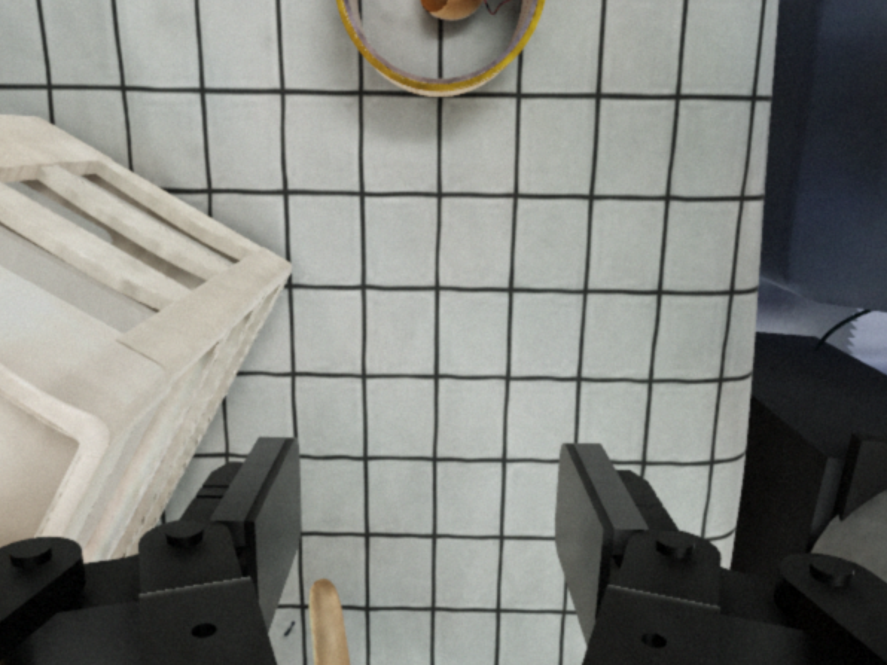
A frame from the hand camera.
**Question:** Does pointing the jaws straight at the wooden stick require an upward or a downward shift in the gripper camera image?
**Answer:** Down

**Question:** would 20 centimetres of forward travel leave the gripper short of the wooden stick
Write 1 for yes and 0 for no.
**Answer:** 0

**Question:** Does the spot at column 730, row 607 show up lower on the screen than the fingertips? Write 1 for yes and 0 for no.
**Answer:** 1

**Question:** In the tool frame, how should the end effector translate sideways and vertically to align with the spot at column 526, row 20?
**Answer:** Right by 3.9 centimetres and up by 10.6 centimetres

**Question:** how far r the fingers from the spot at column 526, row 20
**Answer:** Approximately 26.0 centimetres

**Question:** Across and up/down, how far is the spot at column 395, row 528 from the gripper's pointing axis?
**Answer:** Left by 2.0 centimetres and down by 15.5 centimetres

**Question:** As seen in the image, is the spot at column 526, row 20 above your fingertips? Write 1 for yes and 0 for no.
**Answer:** 1

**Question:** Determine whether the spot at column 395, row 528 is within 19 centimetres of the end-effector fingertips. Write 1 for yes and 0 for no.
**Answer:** 0

